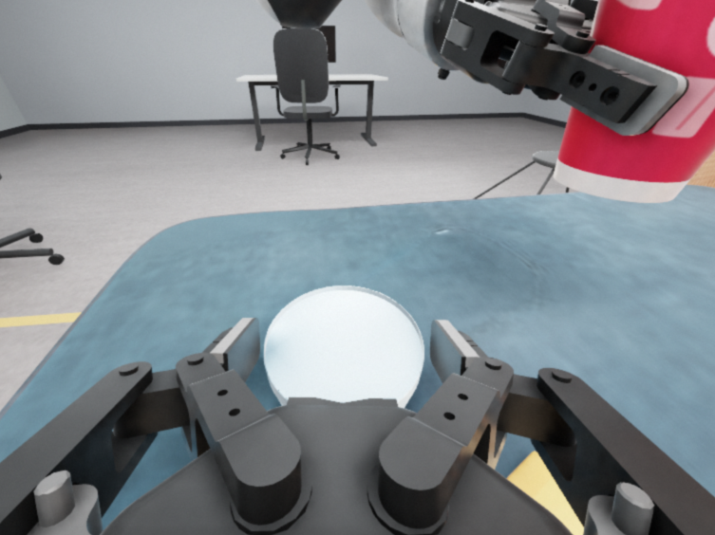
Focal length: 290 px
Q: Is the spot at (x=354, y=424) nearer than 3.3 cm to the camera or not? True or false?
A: false
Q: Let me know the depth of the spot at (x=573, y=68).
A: 12.3 cm
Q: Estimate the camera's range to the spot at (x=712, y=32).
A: 10.1 cm
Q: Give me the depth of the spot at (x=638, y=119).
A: 11.5 cm
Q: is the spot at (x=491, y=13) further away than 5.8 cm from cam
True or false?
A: true
